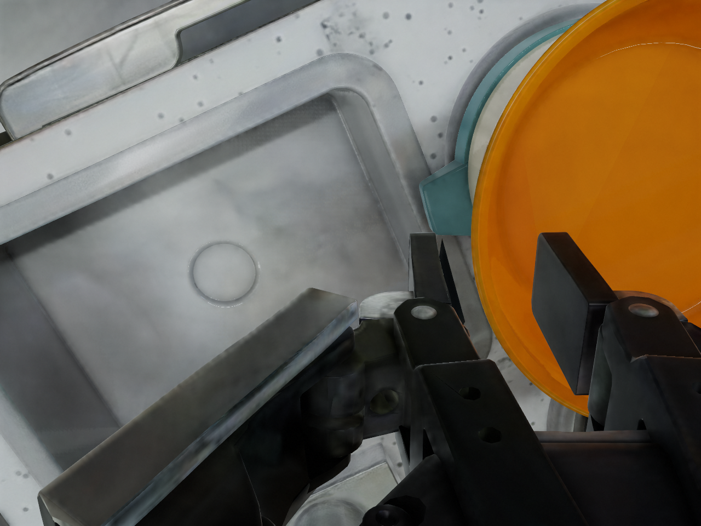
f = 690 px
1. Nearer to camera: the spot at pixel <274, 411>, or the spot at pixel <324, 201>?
the spot at pixel <274, 411>
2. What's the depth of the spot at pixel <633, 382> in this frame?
about 10.4 cm
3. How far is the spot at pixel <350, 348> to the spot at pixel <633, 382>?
about 4.4 cm
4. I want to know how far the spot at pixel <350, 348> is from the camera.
about 11.5 cm
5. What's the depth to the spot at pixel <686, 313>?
about 28.7 cm
